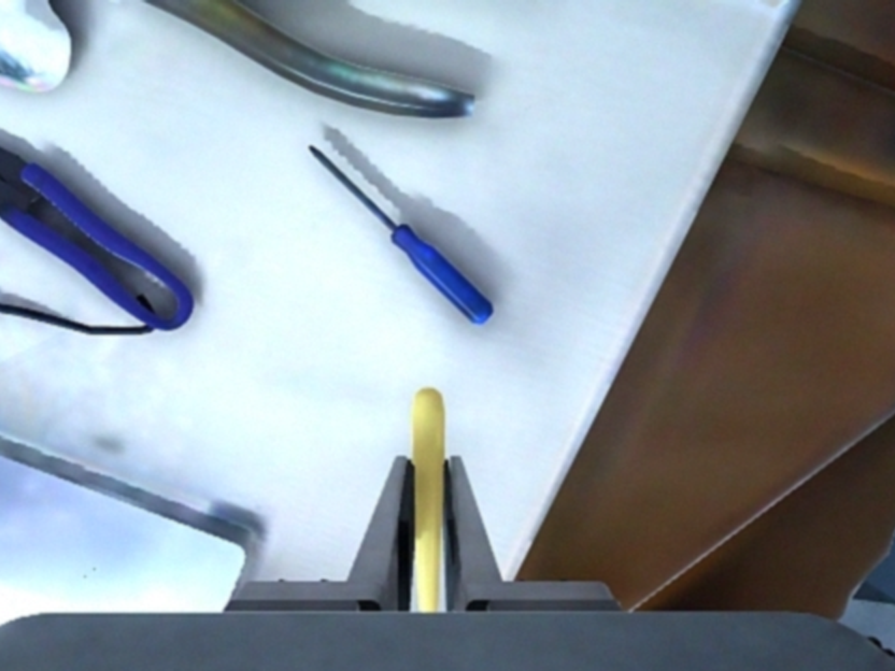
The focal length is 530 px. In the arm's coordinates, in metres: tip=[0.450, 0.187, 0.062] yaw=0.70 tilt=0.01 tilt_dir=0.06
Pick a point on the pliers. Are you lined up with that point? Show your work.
Pliers: pixel (296, 55)
Spot straight below the gripper: (428, 462)
Error right in the image ≈ -0.048 m
Error up in the image ≈ 0.158 m
Image right, in the arm's axes = (cos(yaw), sin(yaw)) = (cos(0.70), sin(0.70)) = (0.765, 0.644)
Image up, in the arm's axes = (-sin(yaw), cos(yaw)) = (-0.644, 0.765)
Move = error right × image right + error up × image up = -0.048 × (0.765, 0.644) + 0.158 × (-0.644, 0.765) = (-0.138, 0.090) m
New position = tip + move = (0.450, 0.187) + (-0.138, 0.090) = (0.312, 0.277) m
Length of the move = √((-0.138)² + 0.090²) = 0.165 m
Lined up (within 0.02 m)? 0.165 ≥ 0.02, so no
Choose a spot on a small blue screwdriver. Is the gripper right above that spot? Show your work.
Small blue screwdriver: pixel (466, 299)
Spot straight below the gripper: (428, 462)
Error right in the image ≈ 0.015 m
Error up in the image ≈ 0.070 m
Image right, in the arm's axes = (cos(yaw), sin(yaw)) = (cos(0.70), sin(0.70)) = (0.765, 0.644)
Image up, in the arm's axes = (-sin(yaw), cos(yaw)) = (-0.644, 0.765)
Move = error right × image right + error up × image up = 0.015 × (0.765, 0.644) + 0.070 × (-0.644, 0.765) = (-0.034, 0.063) m
New position = tip + move = (0.450, 0.187) + (-0.034, 0.063) = (0.416, 0.250) m
Length of the move = √((-0.034)² + 0.063²) = 0.072 m
Lined up (within 0.02 m)? 0.072 ≥ 0.02, so no
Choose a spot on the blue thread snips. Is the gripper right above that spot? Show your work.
Blue thread snips: pixel (19, 172)
Spot straight below the gripper: (428, 462)
Error right in the image ≈ -0.159 m
Error up in the image ≈ 0.118 m
Image right, in the arm's axes = (cos(yaw), sin(yaw)) = (cos(0.70), sin(0.70)) = (0.765, 0.644)
Image up, in the arm's axes = (-sin(yaw), cos(yaw)) = (-0.644, 0.765)
Move = error right × image right + error up × image up = -0.159 × (0.765, 0.644) + 0.118 × (-0.644, 0.765) = (-0.198, -0.012) m
New position = tip + move = (0.450, 0.187) + (-0.198, -0.012) = (0.252, 0.175) m
Length of the move = √((-0.198)² + (-0.012)²) = 0.198 m
Lined up (within 0.02 m)? 0.198 ≥ 0.02, so no
